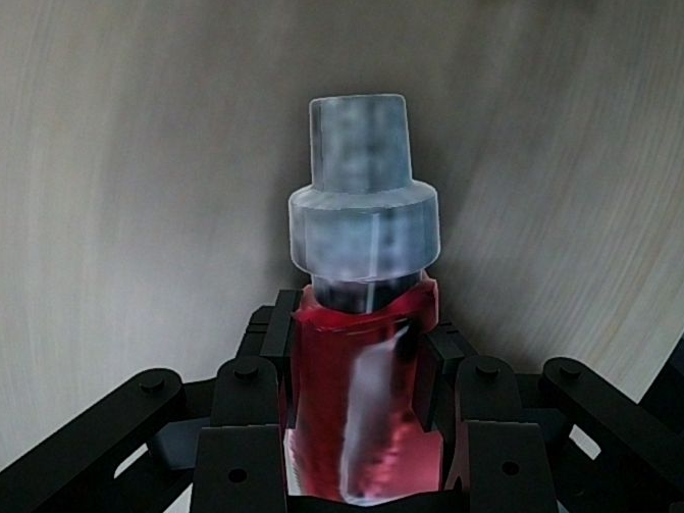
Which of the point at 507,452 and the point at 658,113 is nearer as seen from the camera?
the point at 507,452

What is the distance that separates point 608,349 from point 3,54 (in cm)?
26.7

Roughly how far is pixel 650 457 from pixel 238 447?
68mm

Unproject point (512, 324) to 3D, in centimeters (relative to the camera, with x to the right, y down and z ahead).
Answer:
(6.2, 2.5, 13.6)

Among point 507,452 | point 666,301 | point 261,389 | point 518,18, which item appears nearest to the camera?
point 507,452

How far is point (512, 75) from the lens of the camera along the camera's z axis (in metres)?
0.105

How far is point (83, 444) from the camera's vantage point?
0.052 meters

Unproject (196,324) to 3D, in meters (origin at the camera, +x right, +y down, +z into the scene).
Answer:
(-0.051, 0.024, 0.132)

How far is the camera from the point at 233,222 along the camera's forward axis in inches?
4.72

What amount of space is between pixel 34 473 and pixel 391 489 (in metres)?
0.102

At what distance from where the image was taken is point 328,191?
0.086m

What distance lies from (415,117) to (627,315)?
121 millimetres

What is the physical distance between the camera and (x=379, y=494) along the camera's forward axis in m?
0.113

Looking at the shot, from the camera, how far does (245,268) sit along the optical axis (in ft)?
0.411

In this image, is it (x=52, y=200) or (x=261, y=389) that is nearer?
(x=261, y=389)

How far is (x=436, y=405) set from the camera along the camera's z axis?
0.280 feet

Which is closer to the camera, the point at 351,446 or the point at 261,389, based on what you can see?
the point at 261,389

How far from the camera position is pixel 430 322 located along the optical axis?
0.303ft

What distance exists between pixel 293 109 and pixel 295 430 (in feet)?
0.316

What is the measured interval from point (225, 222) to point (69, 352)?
3.72 inches

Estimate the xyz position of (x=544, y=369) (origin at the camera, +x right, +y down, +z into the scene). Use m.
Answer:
(0.043, 0.024, 0.074)

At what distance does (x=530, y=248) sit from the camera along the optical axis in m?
0.125

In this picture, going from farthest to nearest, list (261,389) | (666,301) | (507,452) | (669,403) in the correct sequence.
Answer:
1. (669,403)
2. (666,301)
3. (261,389)
4. (507,452)
